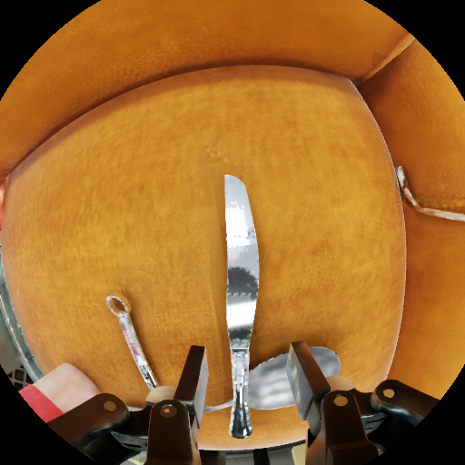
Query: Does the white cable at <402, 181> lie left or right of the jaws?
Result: Right
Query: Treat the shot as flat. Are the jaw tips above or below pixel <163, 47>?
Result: Below
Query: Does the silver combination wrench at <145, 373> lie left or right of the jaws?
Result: Left
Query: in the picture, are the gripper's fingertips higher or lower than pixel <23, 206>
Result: Lower
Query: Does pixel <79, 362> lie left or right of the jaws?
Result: Left
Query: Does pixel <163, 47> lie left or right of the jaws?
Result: Left
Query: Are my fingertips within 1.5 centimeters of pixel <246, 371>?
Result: No
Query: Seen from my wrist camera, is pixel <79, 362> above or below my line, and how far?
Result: Down 8.2 centimeters
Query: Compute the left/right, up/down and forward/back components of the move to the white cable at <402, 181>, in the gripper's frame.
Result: Right 15.0 centimeters, then up 11.3 centimeters, then forward 3.8 centimeters
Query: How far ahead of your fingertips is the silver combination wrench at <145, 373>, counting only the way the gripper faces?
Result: Roughly 3.0 centimeters
